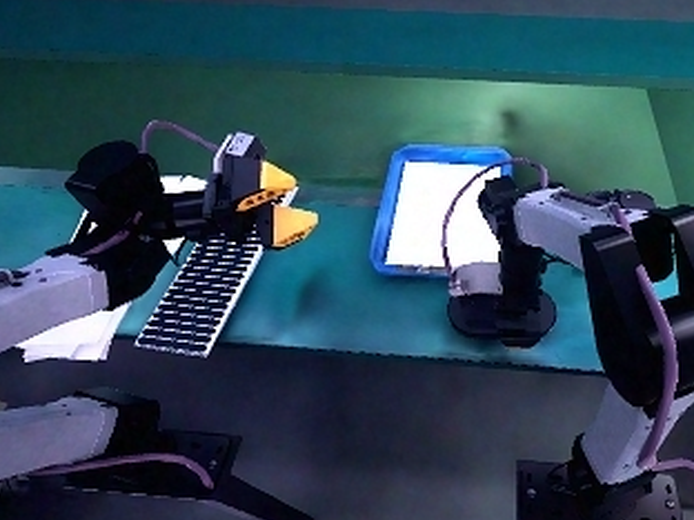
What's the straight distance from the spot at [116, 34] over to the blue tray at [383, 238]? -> 114 cm
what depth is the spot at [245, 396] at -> 161 cm
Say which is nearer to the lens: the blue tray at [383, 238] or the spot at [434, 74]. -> The blue tray at [383, 238]
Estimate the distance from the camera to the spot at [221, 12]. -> 152 cm
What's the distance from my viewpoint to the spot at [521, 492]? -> 59 cm
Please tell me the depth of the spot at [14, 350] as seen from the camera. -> 192 cm
